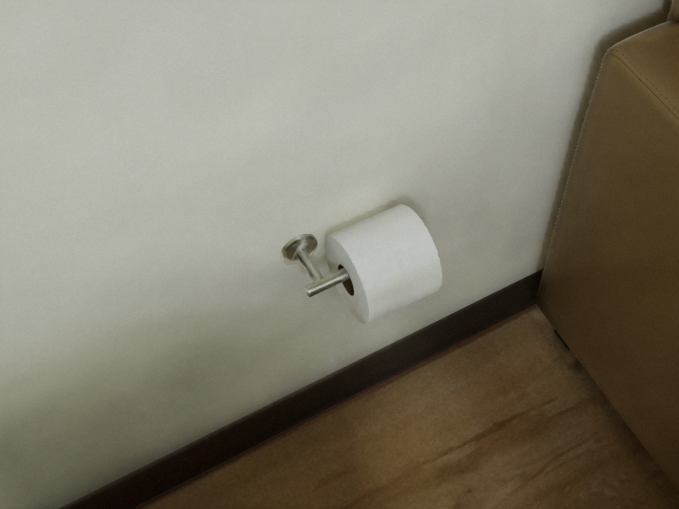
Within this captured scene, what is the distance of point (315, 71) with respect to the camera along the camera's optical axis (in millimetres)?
1221

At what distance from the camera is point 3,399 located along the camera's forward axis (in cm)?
139.2

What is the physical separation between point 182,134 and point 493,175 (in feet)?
1.771

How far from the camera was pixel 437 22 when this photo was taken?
4.145 ft

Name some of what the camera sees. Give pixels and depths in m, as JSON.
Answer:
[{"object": "toilet paper roll", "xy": [402, 259], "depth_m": 1.414}]

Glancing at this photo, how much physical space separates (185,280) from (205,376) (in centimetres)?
24.7

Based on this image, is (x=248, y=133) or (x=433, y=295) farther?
(x=433, y=295)

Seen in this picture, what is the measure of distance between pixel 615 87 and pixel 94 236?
0.635 m

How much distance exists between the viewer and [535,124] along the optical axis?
154.1 cm

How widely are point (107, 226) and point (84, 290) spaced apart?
0.338ft

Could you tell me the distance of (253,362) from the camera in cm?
164.4

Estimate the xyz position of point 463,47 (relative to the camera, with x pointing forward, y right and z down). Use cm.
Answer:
(132.4, 13.9, -23.2)

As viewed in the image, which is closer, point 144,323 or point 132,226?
point 132,226

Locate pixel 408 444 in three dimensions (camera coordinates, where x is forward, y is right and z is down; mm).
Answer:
(1853, 107, 297)

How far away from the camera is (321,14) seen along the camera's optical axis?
3.801 ft

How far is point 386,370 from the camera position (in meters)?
1.892

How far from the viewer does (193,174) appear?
1.248 m

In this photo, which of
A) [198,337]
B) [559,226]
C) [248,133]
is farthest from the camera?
[559,226]
